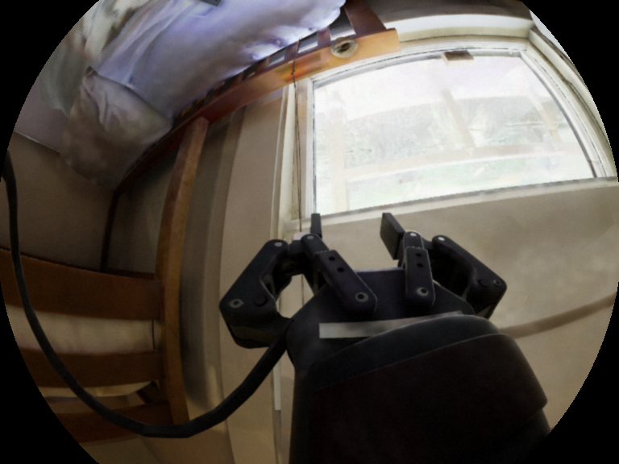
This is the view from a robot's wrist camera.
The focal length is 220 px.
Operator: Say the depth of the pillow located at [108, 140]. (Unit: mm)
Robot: 474 millimetres from the camera.
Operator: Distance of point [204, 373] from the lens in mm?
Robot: I'd estimate 452 millimetres.
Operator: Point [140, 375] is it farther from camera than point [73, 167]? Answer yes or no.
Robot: No.
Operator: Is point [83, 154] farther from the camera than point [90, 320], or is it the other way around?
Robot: Farther: point [83, 154]
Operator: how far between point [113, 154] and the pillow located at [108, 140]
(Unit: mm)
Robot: Somewhere around 74 millimetres.
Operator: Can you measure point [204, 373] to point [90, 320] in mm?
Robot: Approximately 329 millimetres.
